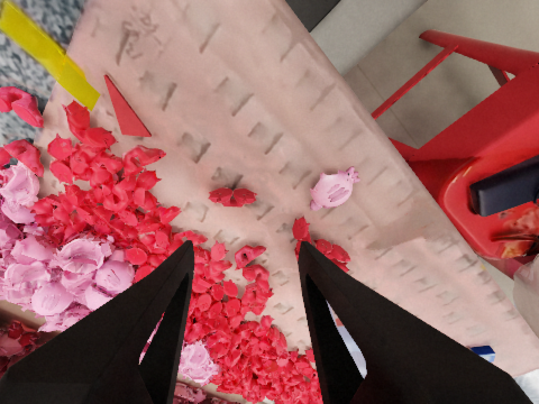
Do I correct left or right to get aligned with the pink half shell at x=26, y=186?
left
Which way should I jog the tool to line it up with point x=434, y=282, left or right?
right
What's the camera depth reading for the pink half shell at x=26, y=186 in millimeters? Number only.
193
What depth does the camera see point x=434, y=282 at in millimeters? Number only.
234
